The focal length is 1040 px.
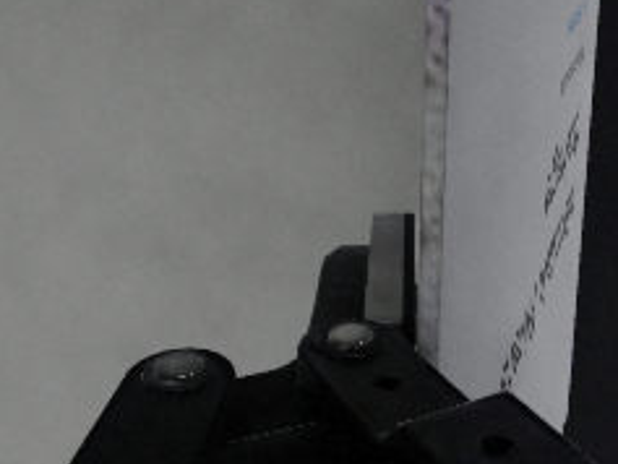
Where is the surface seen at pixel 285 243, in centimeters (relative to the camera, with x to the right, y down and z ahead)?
(-0.6, 0.3, 28.2)

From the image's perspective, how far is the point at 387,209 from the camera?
0.286 m

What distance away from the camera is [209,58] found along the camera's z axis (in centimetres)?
25.8

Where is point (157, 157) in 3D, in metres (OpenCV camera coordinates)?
(-0.037, -0.019, 0.265)

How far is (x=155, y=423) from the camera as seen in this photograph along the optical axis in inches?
4.21

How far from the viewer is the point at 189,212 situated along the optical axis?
272mm

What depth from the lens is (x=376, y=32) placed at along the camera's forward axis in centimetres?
26.6

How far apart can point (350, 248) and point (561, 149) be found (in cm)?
9.0

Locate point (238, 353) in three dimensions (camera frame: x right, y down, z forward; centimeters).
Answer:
(-1.9, 3.3, 29.1)

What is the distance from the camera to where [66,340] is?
278 millimetres

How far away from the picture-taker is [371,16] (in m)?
0.264

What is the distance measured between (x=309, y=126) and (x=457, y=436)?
185mm

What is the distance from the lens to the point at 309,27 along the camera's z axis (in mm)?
261

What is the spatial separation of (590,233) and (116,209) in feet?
0.657

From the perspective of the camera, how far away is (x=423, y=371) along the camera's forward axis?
0.112 metres
